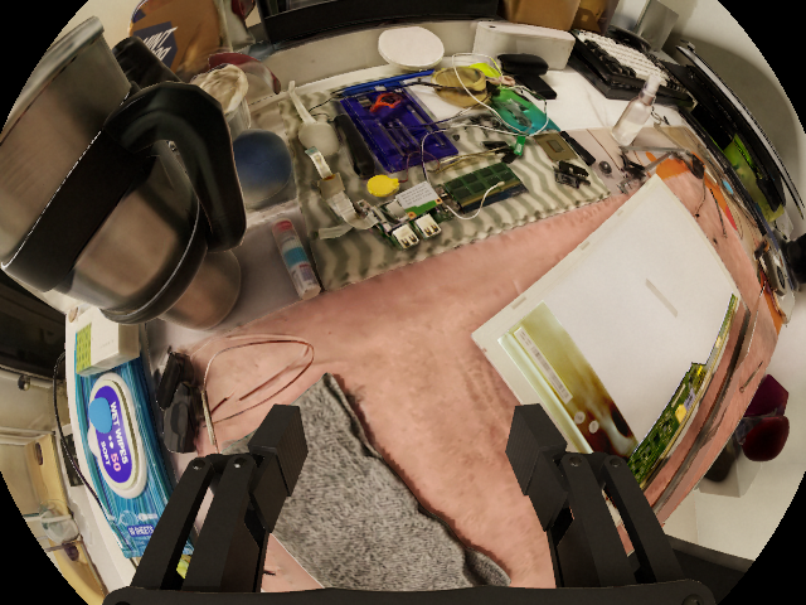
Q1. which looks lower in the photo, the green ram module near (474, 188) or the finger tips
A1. The finger tips

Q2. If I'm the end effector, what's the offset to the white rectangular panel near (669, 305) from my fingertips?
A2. Right: 9 inches / up: 0 inches / forward: 5 inches

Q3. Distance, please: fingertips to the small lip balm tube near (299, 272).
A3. ~6 inches

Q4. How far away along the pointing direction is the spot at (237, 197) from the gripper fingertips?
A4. ~2 inches

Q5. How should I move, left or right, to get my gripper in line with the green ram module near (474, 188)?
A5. Right

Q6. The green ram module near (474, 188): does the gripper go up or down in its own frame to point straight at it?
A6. Up

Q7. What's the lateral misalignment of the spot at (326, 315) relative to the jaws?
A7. Left: 2 inches

